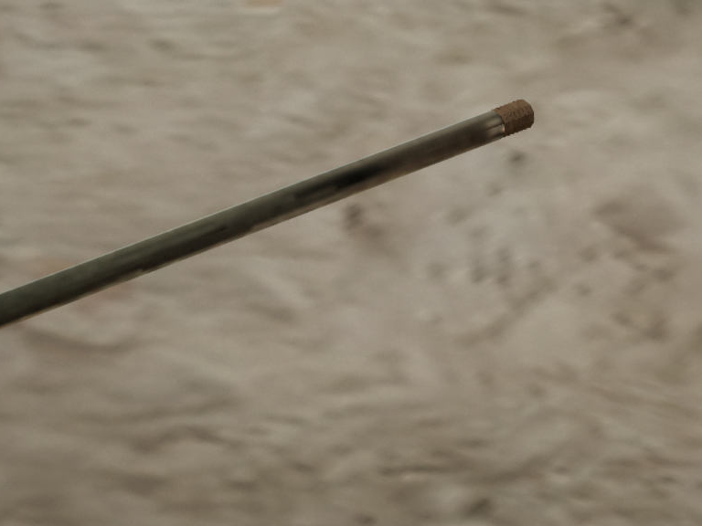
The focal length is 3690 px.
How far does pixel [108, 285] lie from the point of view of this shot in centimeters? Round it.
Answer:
58
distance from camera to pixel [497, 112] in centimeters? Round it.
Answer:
63
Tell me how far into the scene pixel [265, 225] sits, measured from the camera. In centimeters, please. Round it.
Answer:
60
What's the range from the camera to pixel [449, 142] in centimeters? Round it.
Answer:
62
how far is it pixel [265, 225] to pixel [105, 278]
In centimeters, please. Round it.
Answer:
3
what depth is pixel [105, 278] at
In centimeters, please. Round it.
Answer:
58
